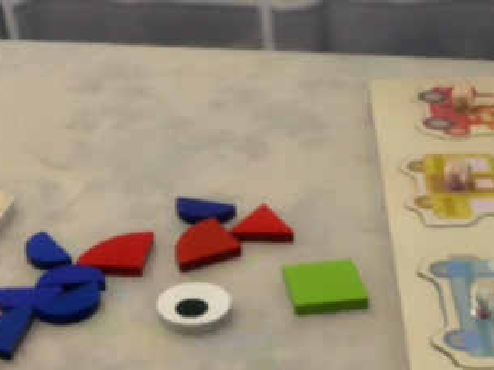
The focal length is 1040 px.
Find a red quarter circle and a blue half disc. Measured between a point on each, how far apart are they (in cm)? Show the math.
Red quarter circle: pixel (198, 251), depth ≈ 38.0 cm
Blue half disc: pixel (63, 274), depth ≈ 37.3 cm
Offset across the image ≈ 4.9 cm
Depth offset = 38.0 − 37.3 = 0.7 cm
Total distance = √(offset across the image² + depth offset²) = √(4.9² + 0.7²) = 4.9 cm
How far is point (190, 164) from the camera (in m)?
0.452
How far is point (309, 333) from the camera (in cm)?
34.2
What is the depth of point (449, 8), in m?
0.536
